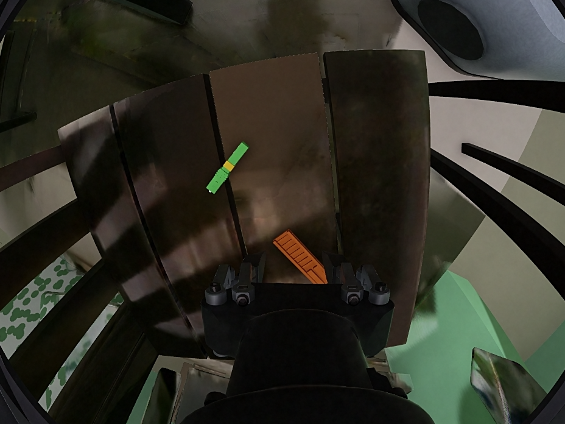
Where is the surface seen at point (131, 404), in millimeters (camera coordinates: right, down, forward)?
(-201, 252, 246)

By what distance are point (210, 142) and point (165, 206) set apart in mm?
77

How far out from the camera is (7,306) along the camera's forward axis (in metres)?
0.455

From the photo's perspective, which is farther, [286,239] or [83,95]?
[83,95]

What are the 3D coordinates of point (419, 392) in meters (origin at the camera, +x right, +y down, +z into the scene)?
(0.355, 0.472, 0.519)

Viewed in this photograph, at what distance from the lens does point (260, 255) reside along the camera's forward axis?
0.643ft

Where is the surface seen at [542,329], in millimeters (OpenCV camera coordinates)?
(1339, 607, 801)

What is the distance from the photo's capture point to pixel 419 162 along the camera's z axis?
20.6 cm

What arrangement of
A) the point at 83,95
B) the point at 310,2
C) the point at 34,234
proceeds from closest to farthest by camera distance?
the point at 34,234 < the point at 310,2 < the point at 83,95

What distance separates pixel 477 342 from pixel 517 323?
68.2cm

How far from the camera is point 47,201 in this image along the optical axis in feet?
2.081

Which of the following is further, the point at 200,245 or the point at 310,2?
the point at 310,2

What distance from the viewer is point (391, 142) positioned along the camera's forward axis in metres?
0.201

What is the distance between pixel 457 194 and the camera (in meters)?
0.561

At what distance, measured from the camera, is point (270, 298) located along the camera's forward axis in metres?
0.124

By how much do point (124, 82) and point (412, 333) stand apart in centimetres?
101.5

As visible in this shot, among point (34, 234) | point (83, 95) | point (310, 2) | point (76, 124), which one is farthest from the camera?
point (83, 95)

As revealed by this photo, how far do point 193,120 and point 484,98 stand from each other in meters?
0.304

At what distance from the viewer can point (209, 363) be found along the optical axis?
19.09 inches

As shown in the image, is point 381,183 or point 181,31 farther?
point 181,31

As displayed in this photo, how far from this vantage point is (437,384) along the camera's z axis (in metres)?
0.482

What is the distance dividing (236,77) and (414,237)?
214 mm

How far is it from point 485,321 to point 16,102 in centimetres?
147.3
